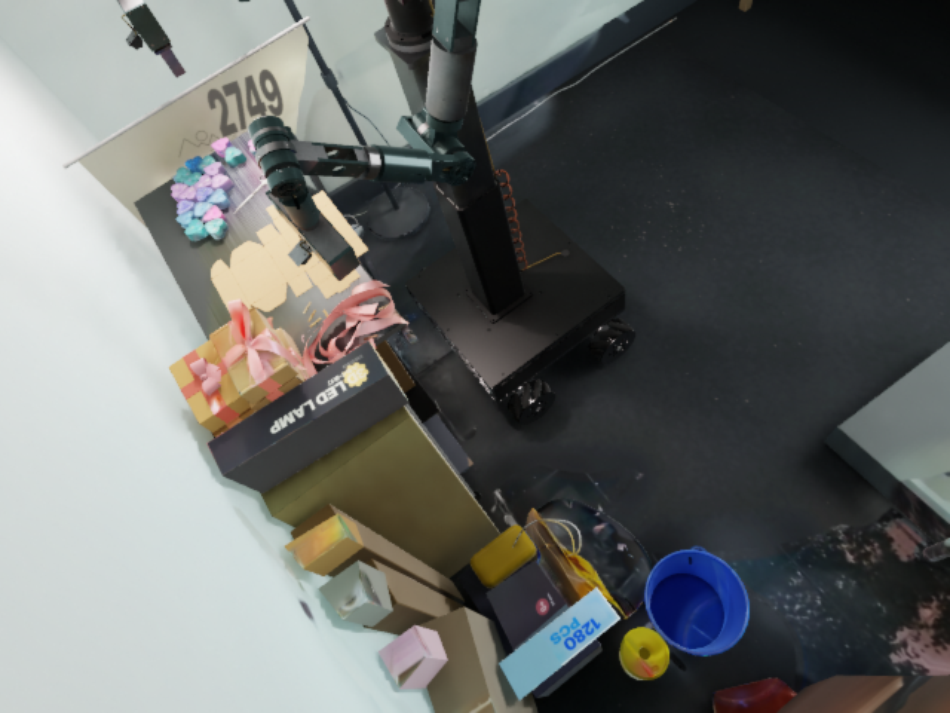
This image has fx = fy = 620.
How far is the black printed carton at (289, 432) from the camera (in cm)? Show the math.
Real size ≈ 30.4 cm
Edges: (221, 475), (390, 371)
Size in the image = √((390 − 221)² + (475 − 371)²) = 198 px
Depth = focal length × real size ÷ size in the image = 620 × 30.4 ÷ 198 = 95.2 cm
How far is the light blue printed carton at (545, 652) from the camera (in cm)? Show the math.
Real size ≈ 27.2 cm
Edges: (509, 682), (608, 602)
Size in the image = √((608 − 509)² + (682 − 602)²) = 127 px
Depth = focal length × real size ÷ size in the image = 620 × 27.2 ÷ 127 = 132.8 cm
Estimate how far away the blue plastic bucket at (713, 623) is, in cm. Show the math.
Real size ≈ 25.3 cm
Edges: (653, 624), (740, 580)
Size in the image = √((740 − 653)² + (624 − 580)²) = 97 px
Depth = focal length × real size ÷ size in the image = 620 × 25.3 ÷ 97 = 161.7 cm
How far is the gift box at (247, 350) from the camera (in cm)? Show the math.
Real size ≈ 13.7 cm
Edges: (226, 323), (277, 388)
Size in the image = √((277 − 226)² + (388 − 323)²) = 83 px
Depth = focal length × real size ÷ size in the image = 620 × 13.7 ÷ 83 = 102.3 cm
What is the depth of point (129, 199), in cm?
151.6
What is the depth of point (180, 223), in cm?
132.2
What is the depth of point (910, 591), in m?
1.715
